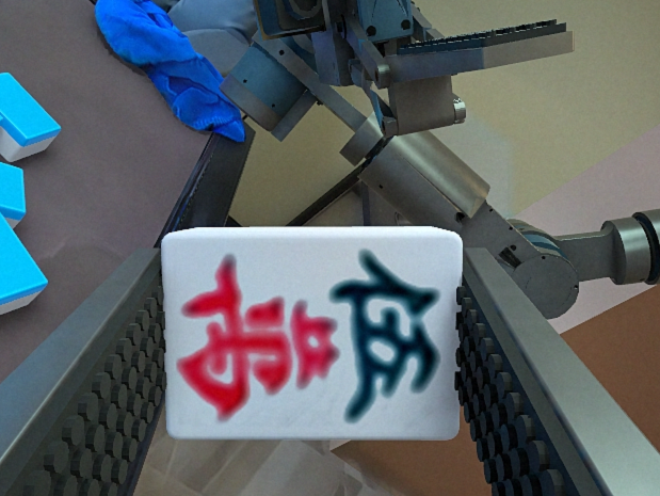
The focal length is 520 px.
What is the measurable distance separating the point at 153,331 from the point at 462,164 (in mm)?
400

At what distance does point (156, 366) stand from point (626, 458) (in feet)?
0.218

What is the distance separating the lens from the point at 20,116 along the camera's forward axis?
0.346 m

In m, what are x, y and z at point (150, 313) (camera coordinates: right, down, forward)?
(-0.028, 0.010, 0.082)

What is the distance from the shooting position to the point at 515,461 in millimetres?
61

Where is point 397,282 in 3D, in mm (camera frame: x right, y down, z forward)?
(11, 6, 89)

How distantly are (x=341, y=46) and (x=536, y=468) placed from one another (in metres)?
0.226

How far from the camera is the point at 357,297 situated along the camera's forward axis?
0.089m

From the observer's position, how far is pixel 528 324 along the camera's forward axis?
0.236 ft

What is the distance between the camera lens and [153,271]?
0.089 meters

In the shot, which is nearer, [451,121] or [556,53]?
[556,53]

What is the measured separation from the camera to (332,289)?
0.291ft

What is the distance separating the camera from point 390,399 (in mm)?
90

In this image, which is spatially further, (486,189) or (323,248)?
(486,189)

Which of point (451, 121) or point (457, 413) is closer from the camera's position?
point (457, 413)

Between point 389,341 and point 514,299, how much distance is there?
2.2 cm

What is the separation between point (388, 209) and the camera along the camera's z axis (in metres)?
1.572

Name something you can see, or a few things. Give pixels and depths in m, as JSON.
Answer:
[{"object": "blue towel", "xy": [156, 45], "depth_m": 0.526}]
